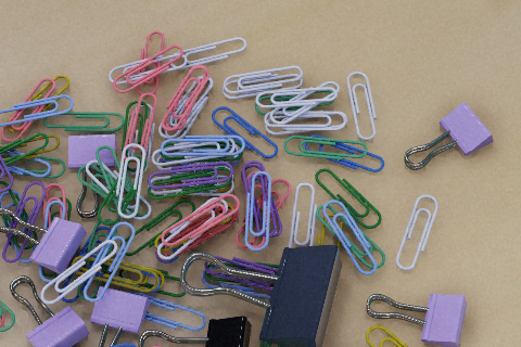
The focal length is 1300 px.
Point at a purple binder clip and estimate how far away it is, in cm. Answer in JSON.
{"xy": [66, 332], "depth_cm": 40.1}
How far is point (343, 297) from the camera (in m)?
0.41
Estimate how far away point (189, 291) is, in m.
0.41
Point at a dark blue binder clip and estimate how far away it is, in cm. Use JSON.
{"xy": [318, 267], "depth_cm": 40.4}
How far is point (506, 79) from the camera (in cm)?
46.2
